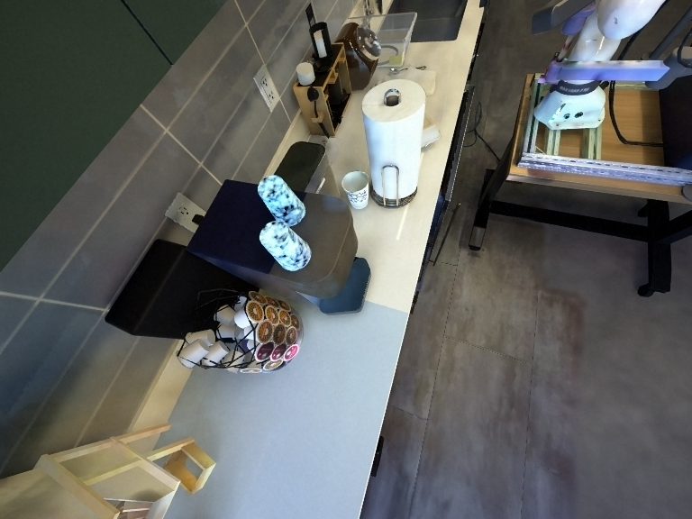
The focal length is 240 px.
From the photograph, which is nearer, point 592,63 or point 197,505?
point 592,63

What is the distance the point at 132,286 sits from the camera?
495mm

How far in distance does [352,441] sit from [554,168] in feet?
3.724

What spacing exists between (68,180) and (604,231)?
80.62 inches

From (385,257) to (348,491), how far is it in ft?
1.960

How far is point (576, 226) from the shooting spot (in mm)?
1385

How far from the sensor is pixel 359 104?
105.0cm

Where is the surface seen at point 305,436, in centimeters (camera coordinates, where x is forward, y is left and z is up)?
(60.8, 10.6, -45.8)

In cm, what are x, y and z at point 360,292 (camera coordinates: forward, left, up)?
(68.2, -4.3, -9.5)

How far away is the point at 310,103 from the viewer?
89.1cm

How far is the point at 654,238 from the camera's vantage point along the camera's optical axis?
127.1cm

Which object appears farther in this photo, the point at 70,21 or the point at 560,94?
the point at 560,94

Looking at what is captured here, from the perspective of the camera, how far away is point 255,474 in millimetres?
599

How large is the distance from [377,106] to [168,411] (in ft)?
3.309

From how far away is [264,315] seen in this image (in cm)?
54.1

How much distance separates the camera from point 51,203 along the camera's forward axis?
17.5cm

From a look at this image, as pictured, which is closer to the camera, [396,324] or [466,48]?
[396,324]
